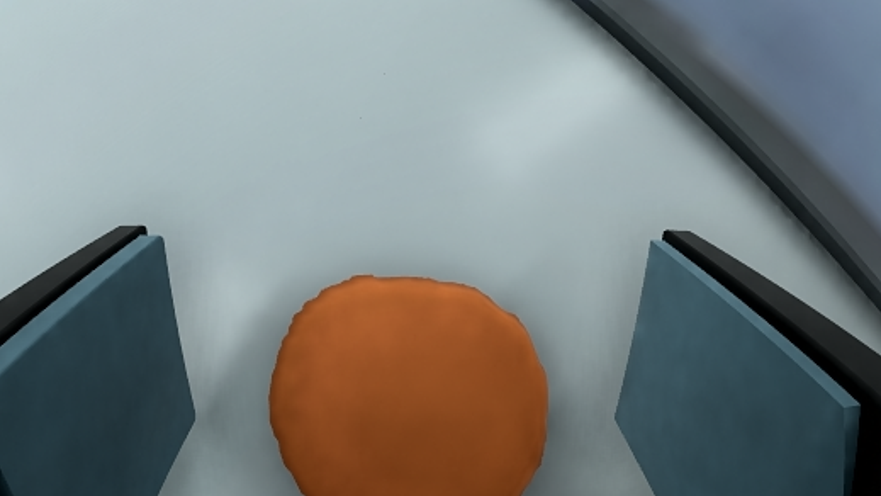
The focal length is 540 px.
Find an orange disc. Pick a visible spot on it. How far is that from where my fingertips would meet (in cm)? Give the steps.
Where the fingertips would meet: pixel (404, 338), depth ≈ 7.0 cm
Orange disc: pixel (384, 422), depth ≈ 7.9 cm
Ahead = object depth - fingertip depth = 7.9 - 7.0 = 0.9 cm
Right of the fingertips ≈ -0.3 cm
Down from the fingertips ≈ 1.4 cm
Straight-line distance = √(ahead² + right² + down²) = √(0.9² + (-0.3)² + 1.4²) = 1.7 cm
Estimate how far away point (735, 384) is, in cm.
4.5
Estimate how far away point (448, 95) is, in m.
0.10
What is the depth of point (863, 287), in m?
0.09
